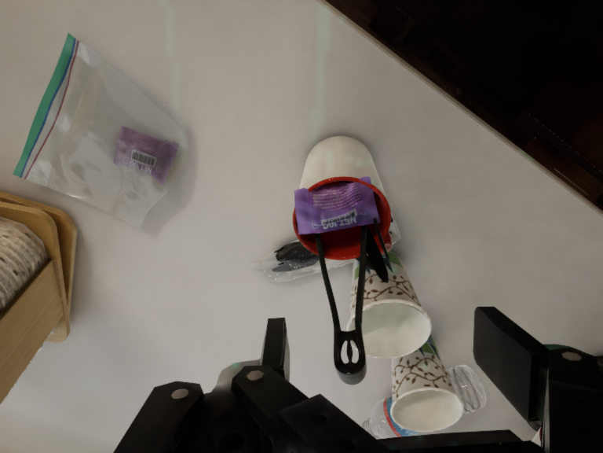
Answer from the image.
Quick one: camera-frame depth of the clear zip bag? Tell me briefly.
Somewhere near 17.2 in.
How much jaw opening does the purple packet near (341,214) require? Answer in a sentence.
I'd estimate 1.6 in.
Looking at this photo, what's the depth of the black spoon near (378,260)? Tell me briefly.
Approximately 15.1 in.
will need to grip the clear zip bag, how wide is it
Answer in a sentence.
My estimate is 6.1 in.
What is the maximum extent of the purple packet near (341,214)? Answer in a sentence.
My estimate is 2.8 in.
